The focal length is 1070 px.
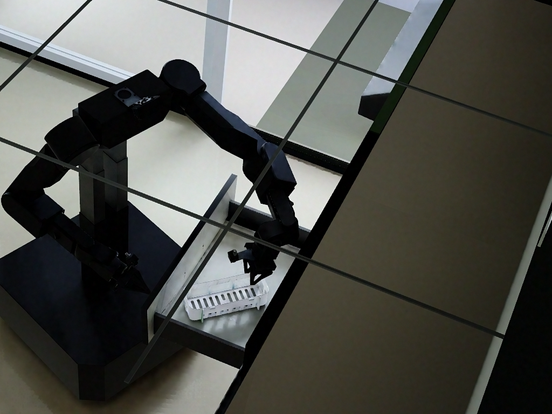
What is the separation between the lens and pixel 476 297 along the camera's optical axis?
1.437 metres

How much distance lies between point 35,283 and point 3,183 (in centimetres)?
80.6

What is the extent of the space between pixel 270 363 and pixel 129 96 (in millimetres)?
1913

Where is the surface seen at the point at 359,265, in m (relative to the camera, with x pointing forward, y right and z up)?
(1.455, 0.114, -0.079)

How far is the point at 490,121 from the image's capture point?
66.72 inches

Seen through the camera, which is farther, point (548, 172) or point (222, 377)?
point (222, 377)

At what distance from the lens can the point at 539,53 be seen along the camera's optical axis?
72.20 inches

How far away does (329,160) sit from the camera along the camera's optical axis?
15.376 ft

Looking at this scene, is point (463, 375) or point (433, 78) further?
point (433, 78)

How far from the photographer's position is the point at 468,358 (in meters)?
1.364

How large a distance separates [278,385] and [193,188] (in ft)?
10.659

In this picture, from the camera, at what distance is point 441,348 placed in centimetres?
137.1

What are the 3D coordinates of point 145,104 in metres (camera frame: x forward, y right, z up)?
(3.032, -0.370, 0.290)

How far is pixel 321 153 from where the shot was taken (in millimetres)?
4712

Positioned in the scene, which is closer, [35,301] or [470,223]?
[470,223]

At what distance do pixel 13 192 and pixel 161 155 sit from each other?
4.665 ft

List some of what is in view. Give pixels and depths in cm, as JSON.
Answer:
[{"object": "white slotted tray", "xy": [186, 301], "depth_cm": 321.5}]

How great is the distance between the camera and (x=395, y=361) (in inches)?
53.11
